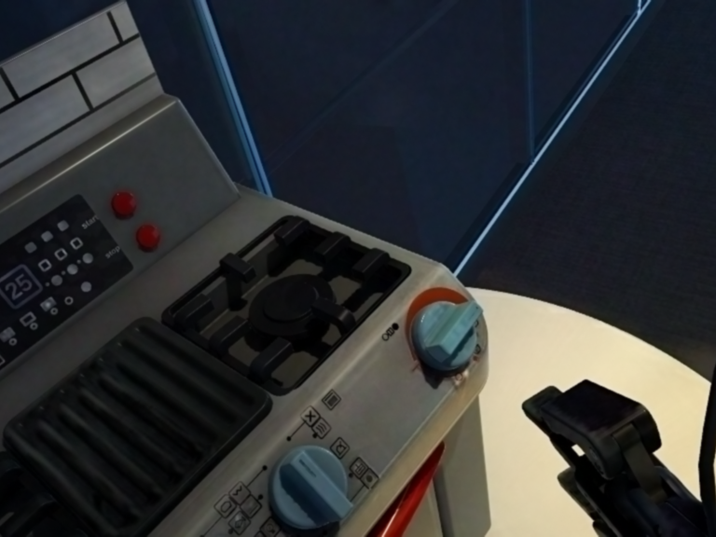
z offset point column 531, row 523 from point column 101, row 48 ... 21.7cm
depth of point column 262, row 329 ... 42.3cm
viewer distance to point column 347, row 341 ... 39.5cm
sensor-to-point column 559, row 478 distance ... 39.6cm
